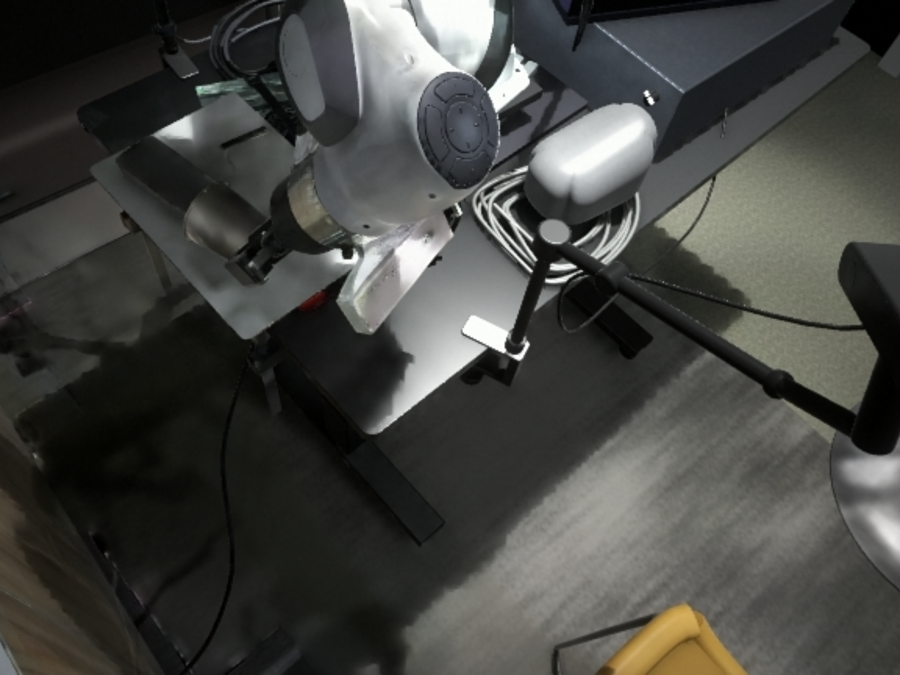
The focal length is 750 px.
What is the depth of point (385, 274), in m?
0.635
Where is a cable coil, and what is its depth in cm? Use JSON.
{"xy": [228, 74], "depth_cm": 101.3}
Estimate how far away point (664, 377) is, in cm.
191.4
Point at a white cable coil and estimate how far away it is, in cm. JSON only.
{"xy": [497, 191], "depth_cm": 95.6}
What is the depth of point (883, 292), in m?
0.405
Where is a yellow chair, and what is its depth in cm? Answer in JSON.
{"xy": [680, 647], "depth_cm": 84.4}
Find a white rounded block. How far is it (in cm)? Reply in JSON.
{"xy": [619, 135], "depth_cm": 88.8}
